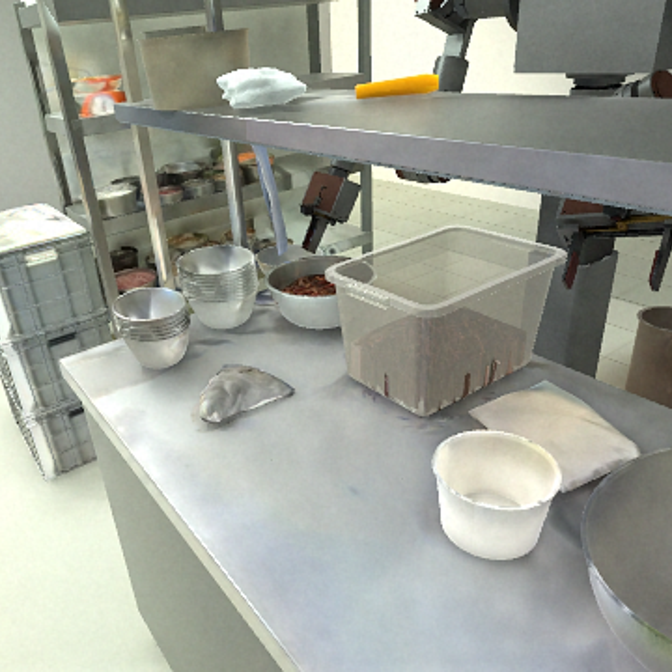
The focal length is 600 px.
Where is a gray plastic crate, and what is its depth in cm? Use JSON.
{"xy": [64, 273], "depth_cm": 197.3}
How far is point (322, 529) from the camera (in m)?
0.760
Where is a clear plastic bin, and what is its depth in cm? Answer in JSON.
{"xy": [448, 292], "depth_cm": 116.2}
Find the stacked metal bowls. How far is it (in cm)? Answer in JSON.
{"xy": [131, 308], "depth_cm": 120.4}
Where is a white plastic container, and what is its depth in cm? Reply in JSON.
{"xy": [495, 488], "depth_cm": 78.0}
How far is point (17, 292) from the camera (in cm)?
191.5
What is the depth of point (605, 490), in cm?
65.2
